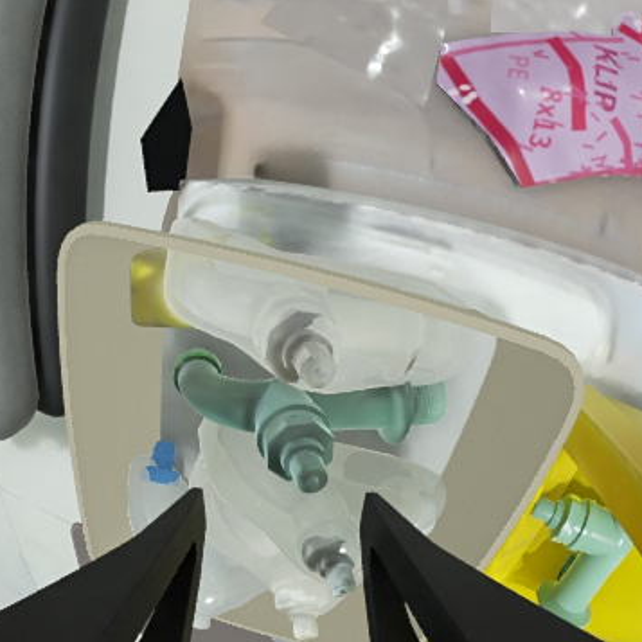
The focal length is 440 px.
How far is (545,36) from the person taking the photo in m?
0.19

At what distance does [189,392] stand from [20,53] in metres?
0.29

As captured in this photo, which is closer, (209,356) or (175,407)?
(209,356)

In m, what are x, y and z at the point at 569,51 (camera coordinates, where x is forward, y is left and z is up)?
(0.190, -0.145, 0.155)

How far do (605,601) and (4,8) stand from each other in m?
0.53

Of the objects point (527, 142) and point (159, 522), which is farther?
point (527, 142)

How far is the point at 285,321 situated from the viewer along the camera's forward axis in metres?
0.11

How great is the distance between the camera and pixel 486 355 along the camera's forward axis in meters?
0.17

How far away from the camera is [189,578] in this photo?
8.7 cm

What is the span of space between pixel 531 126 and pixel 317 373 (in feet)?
0.66

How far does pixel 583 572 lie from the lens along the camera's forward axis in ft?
0.49

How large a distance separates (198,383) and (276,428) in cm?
4.1

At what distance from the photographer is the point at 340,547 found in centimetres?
13.3

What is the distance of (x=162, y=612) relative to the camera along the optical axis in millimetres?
79

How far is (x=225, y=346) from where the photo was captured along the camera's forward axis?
0.618 ft

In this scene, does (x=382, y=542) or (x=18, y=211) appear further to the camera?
(x=18, y=211)

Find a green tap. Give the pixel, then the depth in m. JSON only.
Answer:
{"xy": [295, 419], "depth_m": 0.125}

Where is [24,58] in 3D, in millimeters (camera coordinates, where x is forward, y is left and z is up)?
(227, 209, 201)
